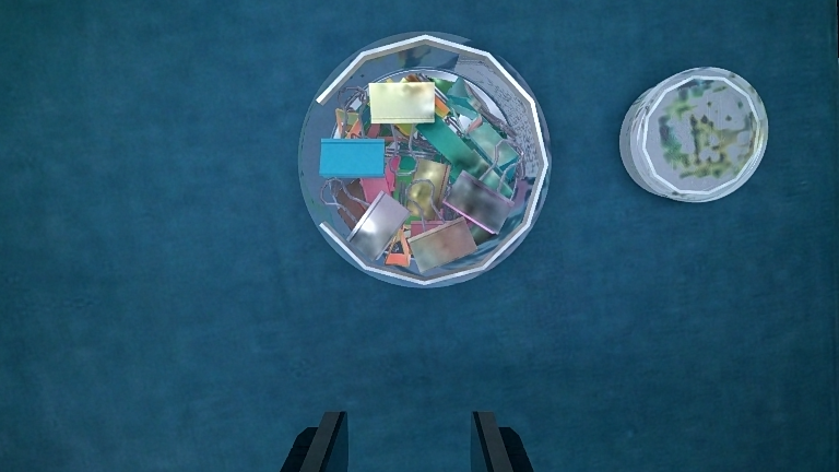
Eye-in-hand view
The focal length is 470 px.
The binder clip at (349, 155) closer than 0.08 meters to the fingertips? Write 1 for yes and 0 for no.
0
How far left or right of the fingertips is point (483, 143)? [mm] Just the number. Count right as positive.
31
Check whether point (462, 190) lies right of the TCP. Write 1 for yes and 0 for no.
1
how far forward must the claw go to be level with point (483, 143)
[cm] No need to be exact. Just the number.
7
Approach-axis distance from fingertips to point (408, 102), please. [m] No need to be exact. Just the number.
0.05
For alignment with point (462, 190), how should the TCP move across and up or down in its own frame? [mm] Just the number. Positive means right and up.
[21, 80]
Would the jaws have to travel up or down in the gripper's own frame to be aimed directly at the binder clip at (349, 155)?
up
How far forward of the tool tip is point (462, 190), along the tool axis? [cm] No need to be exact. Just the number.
5
